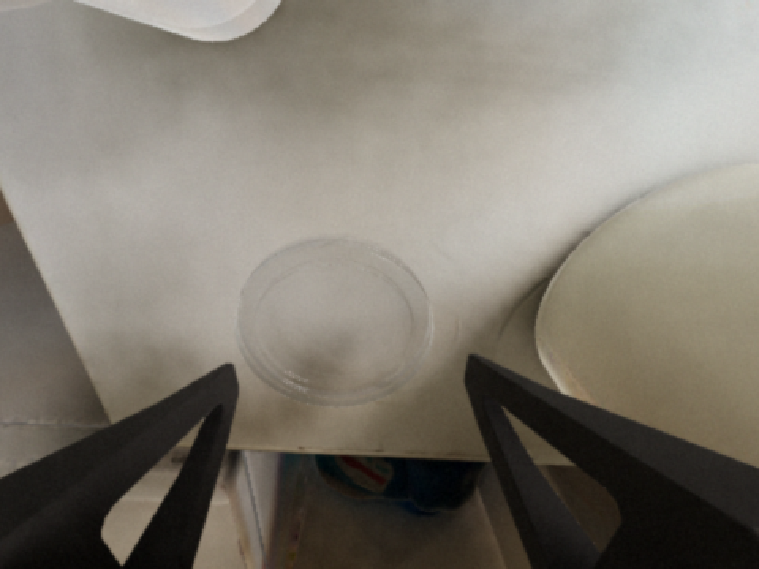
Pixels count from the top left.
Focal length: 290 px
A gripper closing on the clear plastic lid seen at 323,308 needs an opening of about 12.0cm.
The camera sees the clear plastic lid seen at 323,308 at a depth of 17.5cm.
